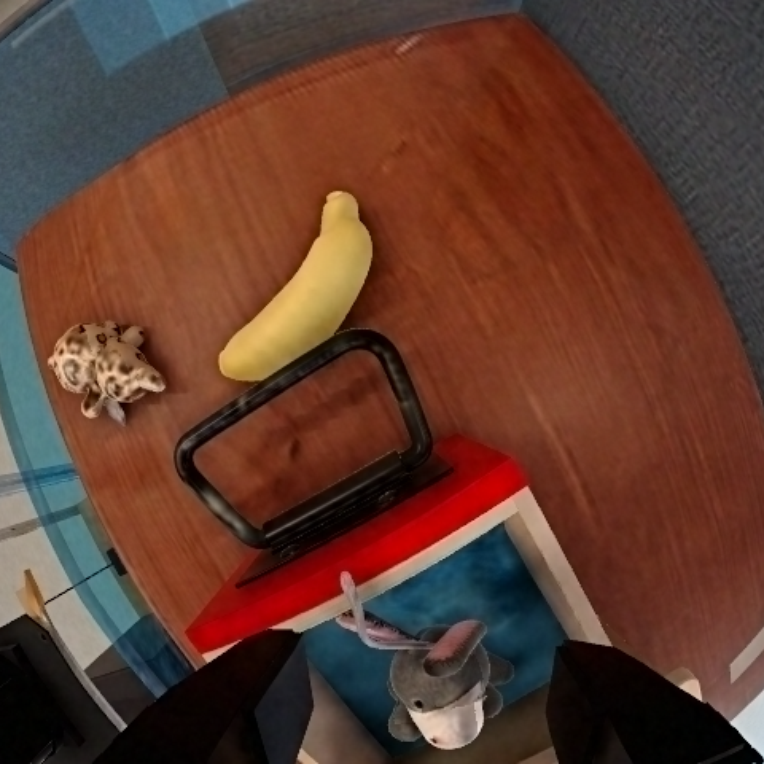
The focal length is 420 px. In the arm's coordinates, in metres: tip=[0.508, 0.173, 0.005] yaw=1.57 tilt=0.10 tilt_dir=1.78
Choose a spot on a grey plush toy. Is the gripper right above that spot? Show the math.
Grey plush toy: pixel (451, 670)
Going straight down, the gripper lands at: (406, 563)
Error right in the image ≈ 0.007 m
Error up in the image ≈ -0.005 m
Image right, in the arm's axes = (cos(yaw), sin(yaw)) = (cos(1.57), sin(1.57)) = (0.001, 1.000)
Image up, in the arm's axes = (-sin(yaw), cos(yaw)) = (-1.000, 0.001)
Move = error right × image right + error up × image up = 0.007 × (0.001, 1.000) + (-0.005) × (-1.000, 0.001) = (0.005, 0.007) m
Goal = tip + move = (0.508, 0.173) + (0.005, 0.007) = (0.513, 0.180) m
Distance to move = √(0.005² + 0.007²) = 0.009 m
Lined up (within 0.02 m)? 0.009 < 0.02, so yes
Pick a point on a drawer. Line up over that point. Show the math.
Drawer: pixel (389, 518)
Going straight down, the gripper lands at: (406, 563)
Error right in the image ≈ -0.006 m
Error up in the image ≈ 0.026 m
Image right, in the arm's axes = (cos(yaw), sin(yaw)) = (cos(1.57), sin(1.57)) = (0.001, 1.000)
Image up, in the arm's axes = (-sin(yaw), cos(yaw)) = (-1.000, 0.001)
Move = error right × image right + error up × image up = -0.006 × (0.001, 1.000) + 0.026 × (-1.000, 0.001) = (-0.026, -0.006) m
Goal = tip + move = (0.508, 0.173) + (-0.026, -0.006) = (0.482, 0.167) m
Distance to move = √((-0.026)² + (-0.006)²) = 0.027 m
Already lined up (within 0.02 m)? 0.027 ≥ 0.02, so no
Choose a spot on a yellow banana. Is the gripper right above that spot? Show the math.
Yellow banana: pixel (336, 292)
Going straight down, the gripper lands at: (406, 563)
Error right in the image ≈ -0.028 m
Error up in the image ≈ 0.106 m
Image right, in the arm's axes = (cos(yaw), sin(yaw)) = (cos(1.57), sin(1.57)) = (0.001, 1.000)
Image up, in the arm's axes = (-sin(yaw), cos(yaw)) = (-1.000, 0.001)
Move = error right × image right + error up × image up = -0.028 × (0.001, 1.000) + 0.106 × (-1.000, 0.001) = (-0.106, -0.028) m
Goal = tip + move = (0.508, 0.173) + (-0.106, -0.028) = (0.402, 0.145) m
Distance to move = √((-0.106)² + (-0.028)²) = 0.110 m
Lined up (within 0.02 m)? 0.110 ≥ 0.02, so no
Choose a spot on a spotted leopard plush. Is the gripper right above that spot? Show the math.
Spotted leopard plush: pixel (109, 354)
Going straight down, the gripper lands at: (406, 563)
Error right in the image ≈ -0.138 m
Error up in the image ≈ 0.081 m
Image right, in the arm's axes = (cos(yaw), sin(yaw)) = (cos(1.57), sin(1.57)) = (0.001, 1.000)
Image up, in the arm's axes = (-sin(yaw), cos(yaw)) = (-1.000, 0.001)
Move = error right × image right + error up × image up = -0.138 × (0.001, 1.000) + 0.081 × (-1.000, 0.001) = (-0.081, -0.138) m
Goal = tip + move = (0.508, 0.173) + (-0.081, -0.138) = (0.427, 0.035) m
Distance to move = √((-0.081)² + (-0.138)²) = 0.160 m
Lined up (within 0.02 m)? 0.160 ≥ 0.02, so no
